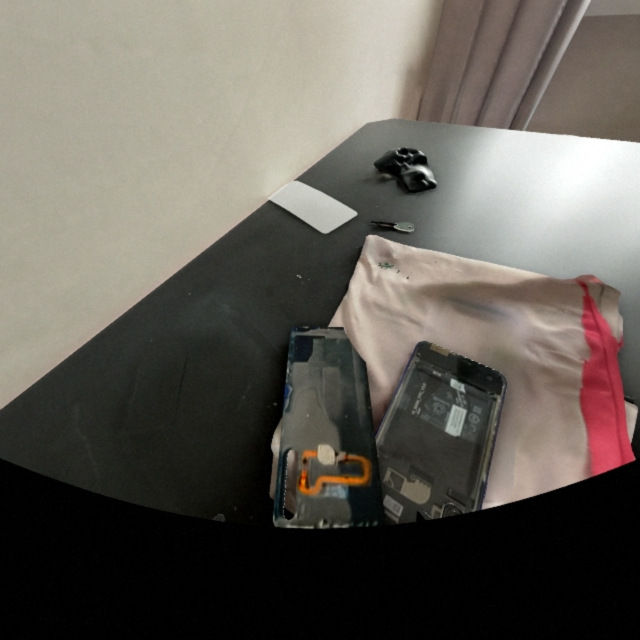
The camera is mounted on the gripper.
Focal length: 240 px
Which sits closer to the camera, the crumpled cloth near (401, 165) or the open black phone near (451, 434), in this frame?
The open black phone.

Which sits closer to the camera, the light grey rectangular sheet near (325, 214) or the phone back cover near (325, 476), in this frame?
The phone back cover.

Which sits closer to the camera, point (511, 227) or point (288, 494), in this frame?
Point (288, 494).

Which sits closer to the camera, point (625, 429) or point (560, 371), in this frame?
Point (625, 429).

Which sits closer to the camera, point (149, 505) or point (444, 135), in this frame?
Point (149, 505).

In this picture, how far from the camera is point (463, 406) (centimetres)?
19.0cm.

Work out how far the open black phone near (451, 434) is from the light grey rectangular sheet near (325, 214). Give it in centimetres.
32.7cm.

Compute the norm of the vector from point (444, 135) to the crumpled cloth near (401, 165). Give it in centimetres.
20.6cm.

